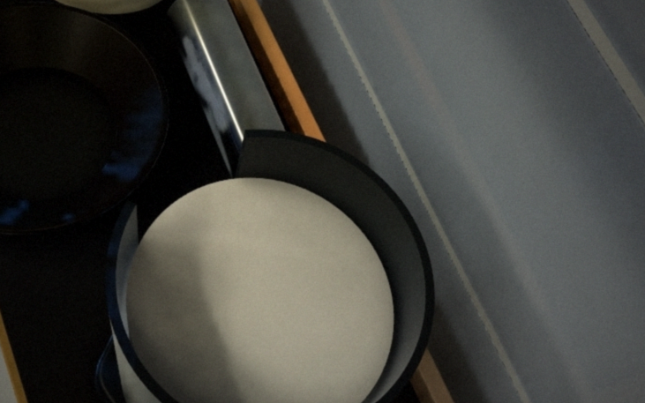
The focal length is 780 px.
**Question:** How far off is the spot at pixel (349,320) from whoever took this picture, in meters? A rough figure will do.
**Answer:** Approx. 0.18 m

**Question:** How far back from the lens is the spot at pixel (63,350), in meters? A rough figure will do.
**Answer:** Approx. 0.22 m

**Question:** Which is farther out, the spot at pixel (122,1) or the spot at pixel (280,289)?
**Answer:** The spot at pixel (122,1)

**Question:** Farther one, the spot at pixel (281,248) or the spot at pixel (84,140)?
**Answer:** The spot at pixel (84,140)

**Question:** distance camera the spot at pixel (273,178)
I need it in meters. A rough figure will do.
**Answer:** Approx. 0.19 m

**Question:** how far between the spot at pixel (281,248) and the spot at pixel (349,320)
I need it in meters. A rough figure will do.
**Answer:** Approx. 0.02 m

